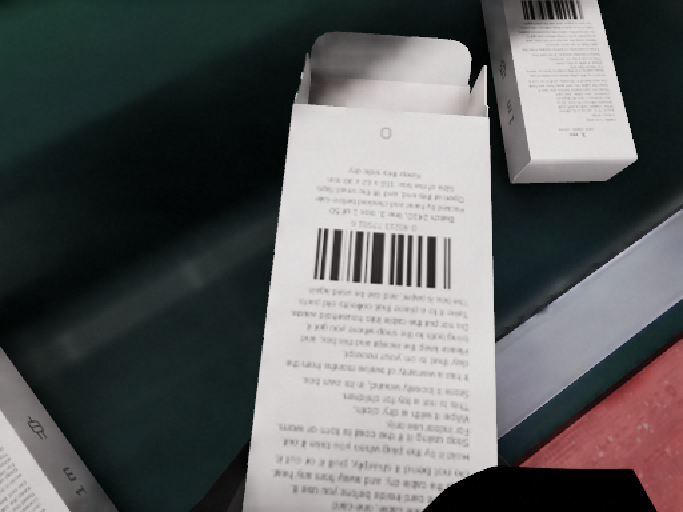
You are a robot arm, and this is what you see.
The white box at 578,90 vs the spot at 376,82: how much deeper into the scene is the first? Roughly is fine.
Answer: 4 inches
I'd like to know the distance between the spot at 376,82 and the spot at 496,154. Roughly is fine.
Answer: 6 inches
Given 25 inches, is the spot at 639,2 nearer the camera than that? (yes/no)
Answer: yes
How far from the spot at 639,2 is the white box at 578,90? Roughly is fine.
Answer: 5 inches
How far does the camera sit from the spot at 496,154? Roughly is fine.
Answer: 10 inches
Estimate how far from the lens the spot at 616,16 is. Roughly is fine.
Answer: 12 inches
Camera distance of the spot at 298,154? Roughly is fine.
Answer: 5 inches
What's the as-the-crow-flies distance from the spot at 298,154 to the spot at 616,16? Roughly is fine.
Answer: 12 inches
